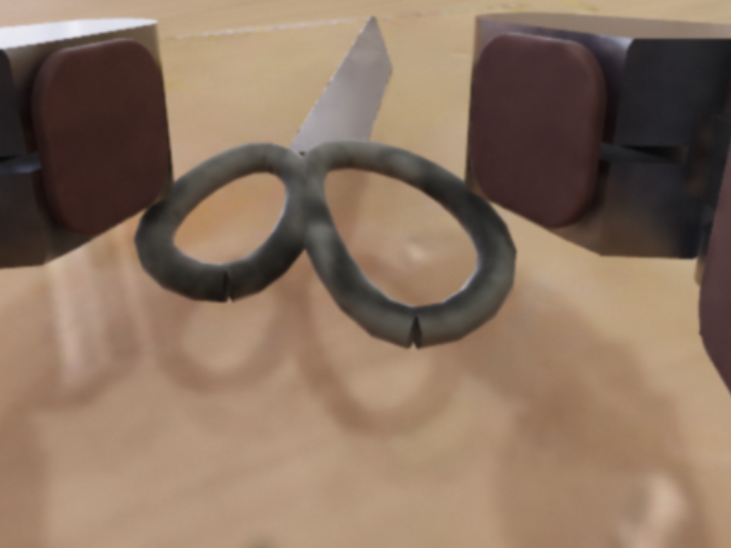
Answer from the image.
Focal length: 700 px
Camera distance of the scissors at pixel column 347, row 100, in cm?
The scissors at pixel column 347, row 100 has a depth from the camera of 17.4 centimeters.
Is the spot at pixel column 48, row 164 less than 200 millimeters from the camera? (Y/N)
Y
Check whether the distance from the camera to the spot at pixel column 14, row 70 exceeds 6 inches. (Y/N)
N
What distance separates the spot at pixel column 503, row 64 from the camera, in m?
The spot at pixel column 503, row 64 lies at roughly 0.120 meters from the camera.
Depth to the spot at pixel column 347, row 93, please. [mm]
The camera is separated from the spot at pixel column 347, row 93 by 177 millimeters.
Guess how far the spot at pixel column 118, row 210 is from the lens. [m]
The estimated depth of the spot at pixel column 118, row 210 from the camera is 0.118 meters.
